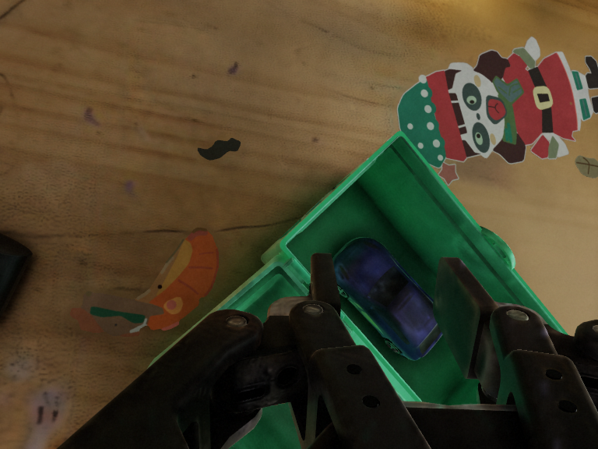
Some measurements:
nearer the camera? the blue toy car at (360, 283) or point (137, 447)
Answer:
point (137, 447)
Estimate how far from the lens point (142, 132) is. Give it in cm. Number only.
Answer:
24.8
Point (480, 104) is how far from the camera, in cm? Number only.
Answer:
31.1
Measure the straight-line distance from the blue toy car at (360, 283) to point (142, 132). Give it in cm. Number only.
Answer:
13.1
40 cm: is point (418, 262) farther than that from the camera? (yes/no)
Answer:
No
